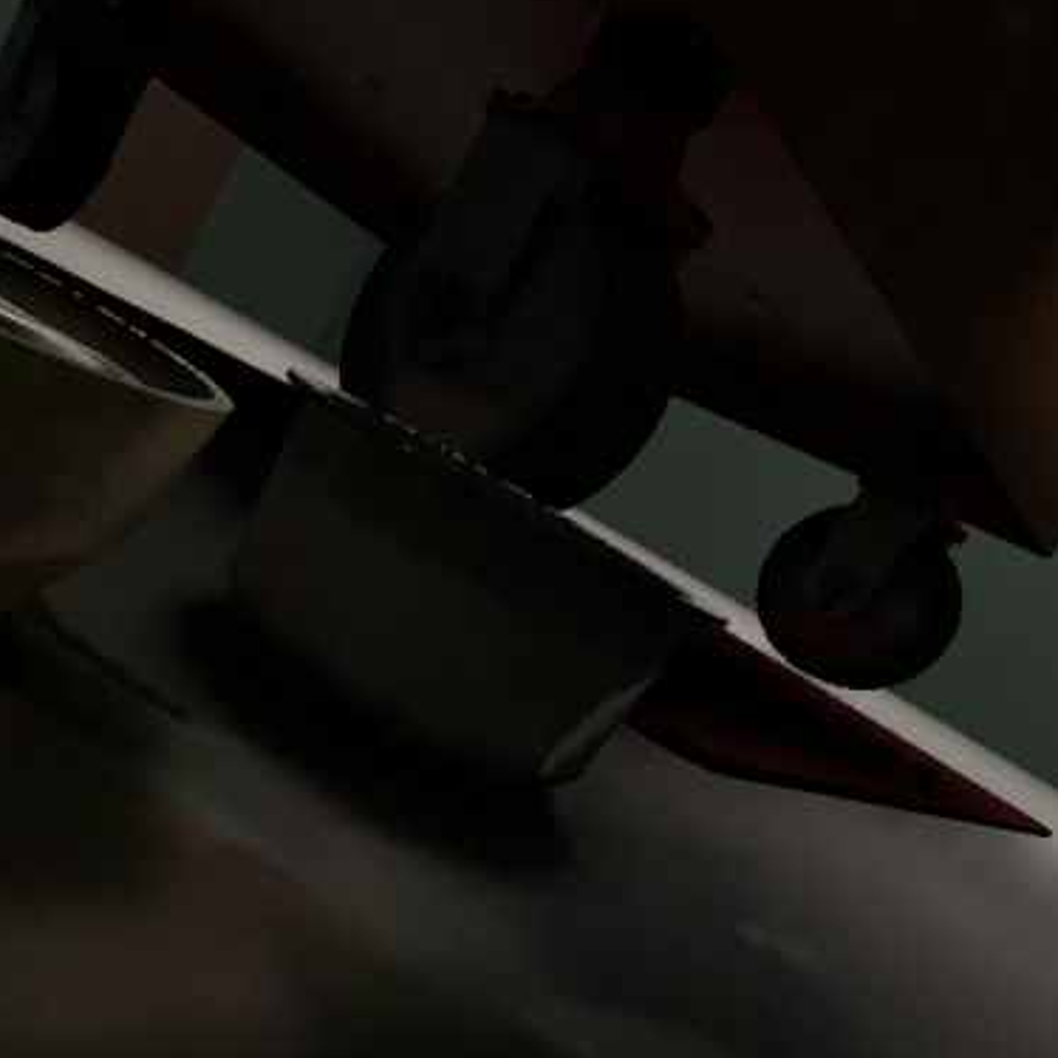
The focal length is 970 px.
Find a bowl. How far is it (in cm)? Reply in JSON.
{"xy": [513, 595], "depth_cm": 14.4}
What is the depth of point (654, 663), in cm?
16.3
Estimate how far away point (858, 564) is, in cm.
63.7
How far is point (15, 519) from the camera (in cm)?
9.1
